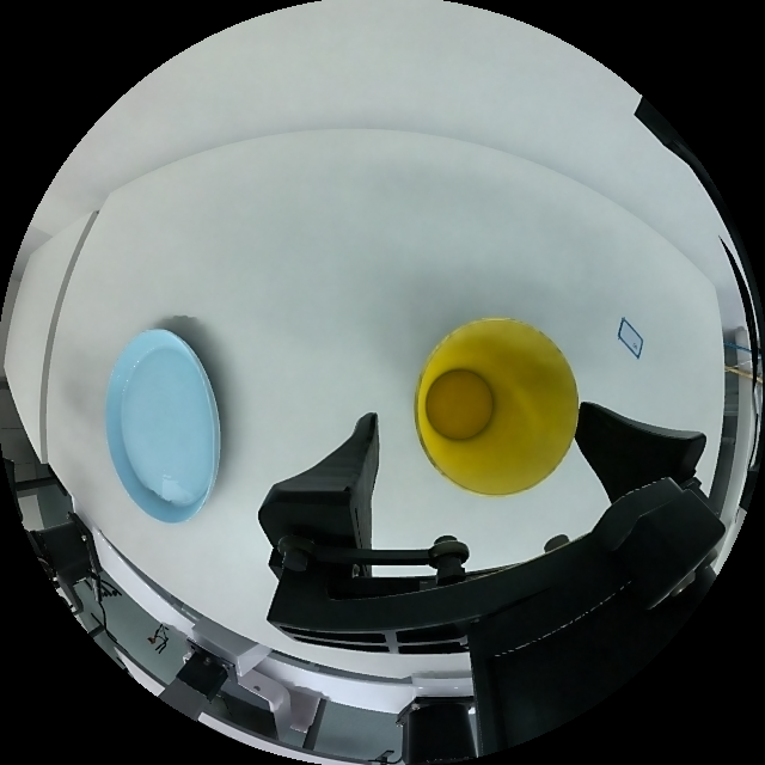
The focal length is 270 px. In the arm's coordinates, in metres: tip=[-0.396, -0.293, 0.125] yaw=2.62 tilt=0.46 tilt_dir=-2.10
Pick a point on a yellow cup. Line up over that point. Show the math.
Yellow cup: pixel (482, 430)
Where the gripper would land: (461, 416)
Offset right in the image ≈ 0.015 m
Offset up in the image ≈ -0.011 m
Image right, in the arm's axes = (cos(yaw), sin(yaw)) = (cos(2.62), sin(2.62)) = (-0.867, 0.498)
Image up, in the arm's axes = (-sin(yaw), cos(yaw)) = (-0.498, -0.867)
Move = offset right × image right + offset up × image up = 0.015 × (-0.867, 0.498) + (-0.011) × (-0.498, -0.867) = (-0.008, 0.017) m
Goal = tip + move = (-0.396, -0.293) + (-0.008, 0.017) = (-0.404, -0.276) m
Distance to move = √((-0.008)² + 0.017²) = 0.019 m
Lined up before the move (within 0.02 m)? 0.019 < 0.02, so yes
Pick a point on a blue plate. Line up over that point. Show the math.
Blue plate: pixel (176, 460)
Where the gripper would land: (461, 416)
Offset right in the image ≈ -0.250 m
Offset up in the image ≈ -0.041 m
Image right, in the arm's axes = (cos(yaw), sin(yaw)) = (cos(2.62), sin(2.62)) = (-0.867, 0.498)
Image up, in the arm's axes = (-sin(yaw), cos(yaw)) = (-0.498, -0.867)
Move = offset right × image right + offset up × image up = -0.250 × (-0.867, 0.498) + (-0.041) × (-0.498, -0.867) = (0.237, -0.089) m
Goal = tip + move = (-0.396, -0.293) + (0.237, -0.089) = (-0.159, -0.382) m
Distance to move = √(0.237² + (-0.089)²) = 0.253 m
Lined up before the move (within 0.02 m)? 0.253 ≥ 0.02, so no
